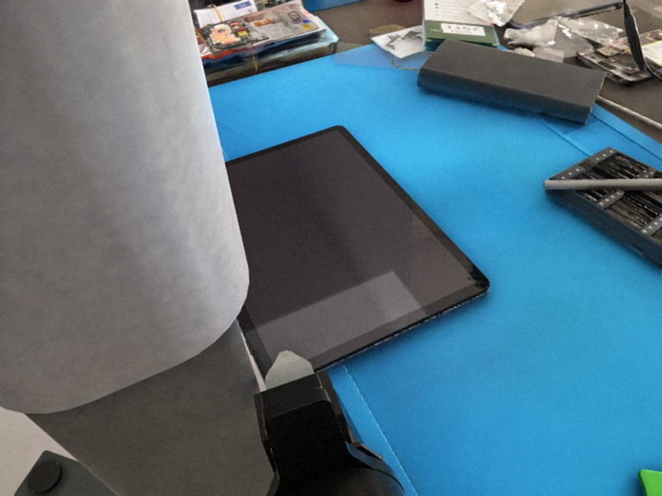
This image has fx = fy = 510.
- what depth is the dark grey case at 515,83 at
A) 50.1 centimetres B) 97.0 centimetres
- A
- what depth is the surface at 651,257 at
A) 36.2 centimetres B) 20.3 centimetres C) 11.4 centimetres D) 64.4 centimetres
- A
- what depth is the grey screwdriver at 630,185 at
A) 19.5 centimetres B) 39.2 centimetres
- B
